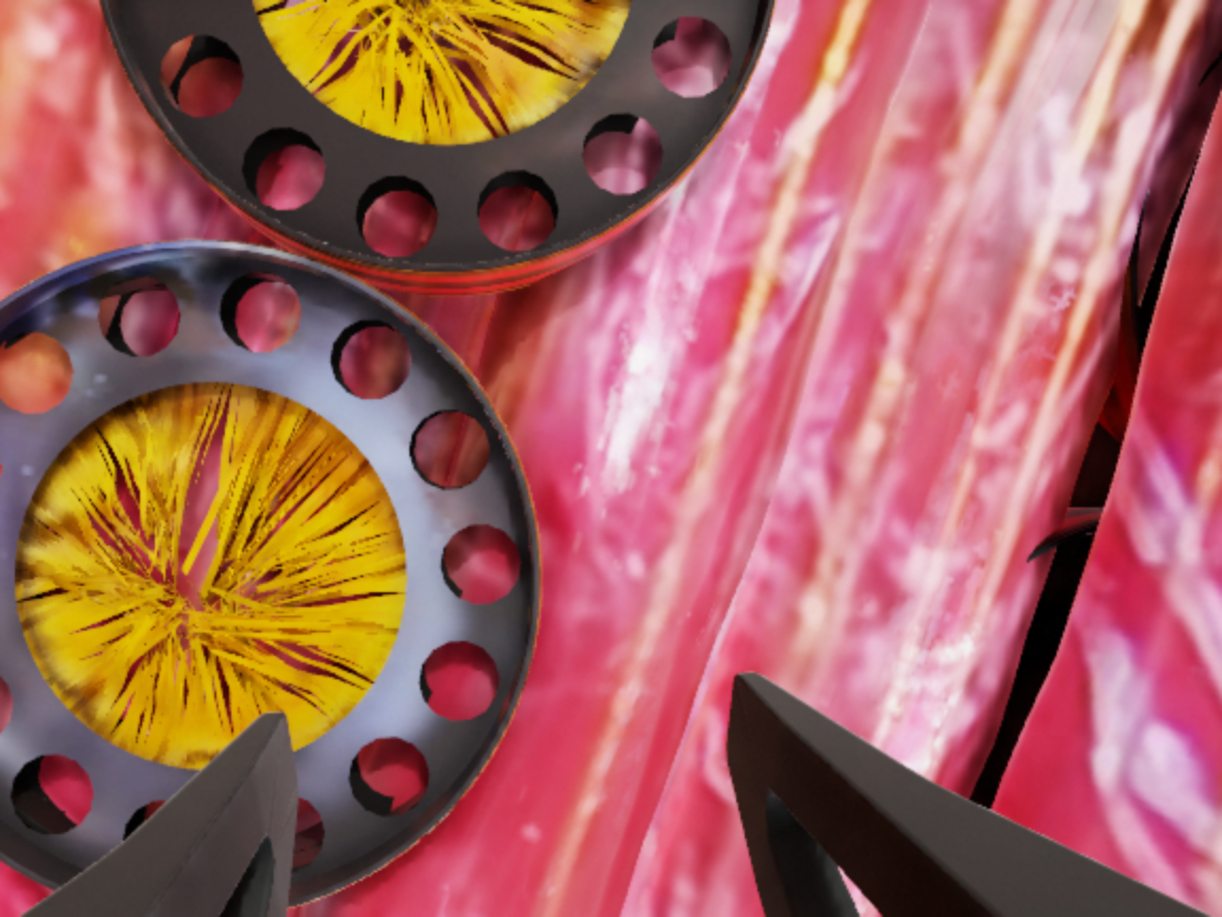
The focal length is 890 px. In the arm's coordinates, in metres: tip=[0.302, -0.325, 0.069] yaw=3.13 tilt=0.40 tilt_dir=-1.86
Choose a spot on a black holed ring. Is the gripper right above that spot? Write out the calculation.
Black holed ring: at (124, 786)
Spot straight below the gripper: (441, 574)
Offset right in the picture ≈ -0.081 m
Offset up in the picture ≈ -0.050 m
Picture right, in the arm's axes = (cos(yaw), sin(yaw)) = (cos(3.13), sin(3.13)) = (-1.000, 0.012)
Picture up, in the arm's axes = (-sin(yaw), cos(yaw)) = (-0.012, -1.000)
Move = offset right × picture right + offset up × picture up = -0.081 × (-1.000, 0.012) + (-0.050) × (-0.012, -1.000) = (0.082, 0.049) m
Target = tip + move = (0.302, -0.325) + (0.082, 0.049) = (0.384, -0.276) m
Length of the move = √(0.082² + 0.049²) = 0.096 m
Lined up (within 0.02 m)? 0.096 ≥ 0.02, so no
